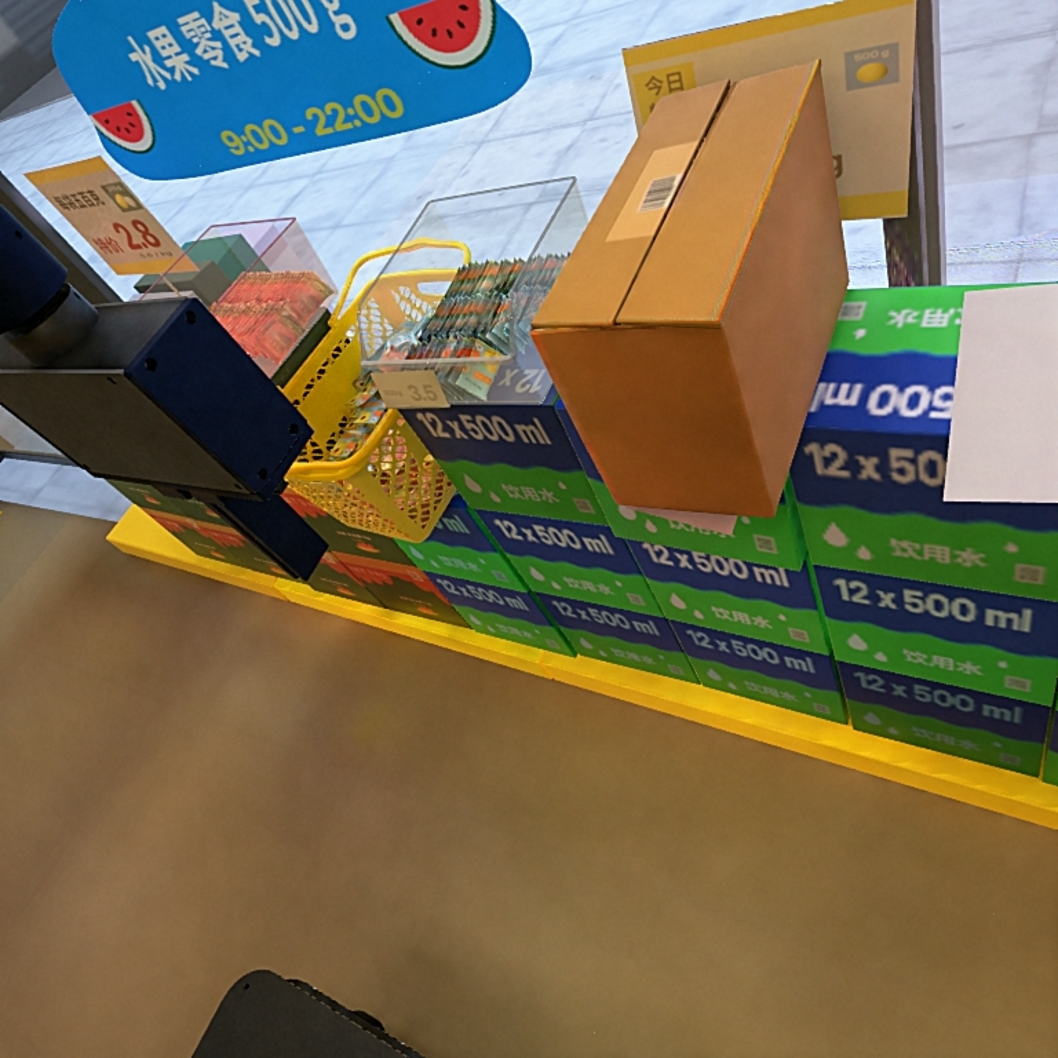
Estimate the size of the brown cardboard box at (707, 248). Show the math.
True size ≈ 43.9 cm
Edge pixels: (625, 505), (763, 74)
Apparent size = √((763 - 625)² + (505 - 74)²) = 453 px
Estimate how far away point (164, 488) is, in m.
0.420
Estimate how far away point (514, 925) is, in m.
1.552
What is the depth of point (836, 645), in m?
1.197
